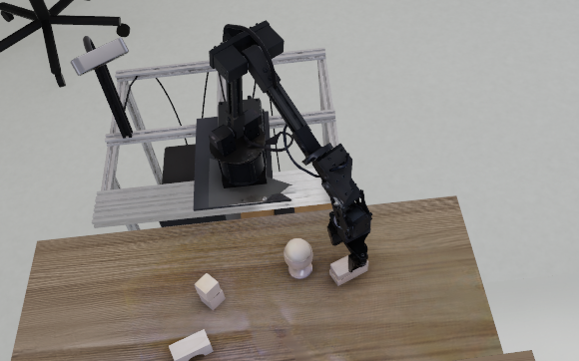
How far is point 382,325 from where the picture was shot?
1055 millimetres

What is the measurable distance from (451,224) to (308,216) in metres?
0.26

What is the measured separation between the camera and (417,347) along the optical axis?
1.02 meters

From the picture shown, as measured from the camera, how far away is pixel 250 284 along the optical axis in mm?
1127

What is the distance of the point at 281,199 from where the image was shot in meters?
1.24

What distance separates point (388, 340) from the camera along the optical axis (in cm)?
103.7

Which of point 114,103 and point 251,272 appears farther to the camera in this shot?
point 114,103

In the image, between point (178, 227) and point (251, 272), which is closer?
point (251, 272)

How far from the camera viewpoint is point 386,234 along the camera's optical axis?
1.17 metres

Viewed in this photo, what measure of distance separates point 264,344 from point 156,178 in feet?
2.88

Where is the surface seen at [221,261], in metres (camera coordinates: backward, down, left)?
(-1.162, 0.147, 0.123)

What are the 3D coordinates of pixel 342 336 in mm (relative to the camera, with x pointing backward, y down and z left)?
(-1049, 255, -87)

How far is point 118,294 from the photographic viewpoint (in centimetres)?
113.7

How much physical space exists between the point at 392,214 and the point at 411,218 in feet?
0.12

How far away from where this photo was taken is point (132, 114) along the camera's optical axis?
1.62m

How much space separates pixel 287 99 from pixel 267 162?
370 mm

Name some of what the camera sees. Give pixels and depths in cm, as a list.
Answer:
- wooden arch block (179,353): 102.2 cm
- white block (206,286): 106.2 cm
- wooden egg cup (303,265): 108.7 cm
